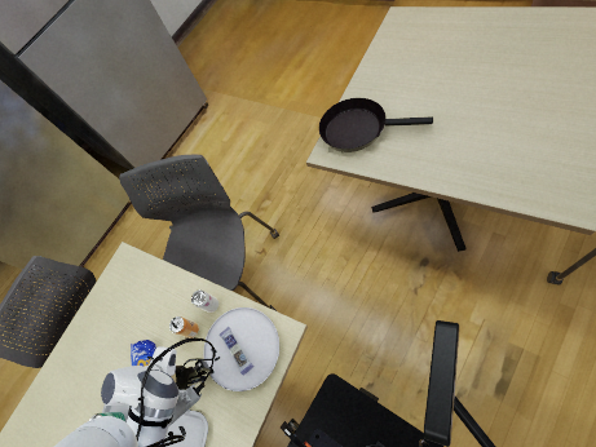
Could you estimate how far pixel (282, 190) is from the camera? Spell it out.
seven feet
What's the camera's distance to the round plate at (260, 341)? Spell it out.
three feet
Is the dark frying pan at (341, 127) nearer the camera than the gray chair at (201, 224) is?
yes
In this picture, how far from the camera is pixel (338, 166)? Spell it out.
four feet
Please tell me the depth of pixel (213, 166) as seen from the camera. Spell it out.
eight feet
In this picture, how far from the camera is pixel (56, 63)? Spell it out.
six feet
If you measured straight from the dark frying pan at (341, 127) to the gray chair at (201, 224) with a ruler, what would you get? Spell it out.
three feet
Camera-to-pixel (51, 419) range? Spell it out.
three feet
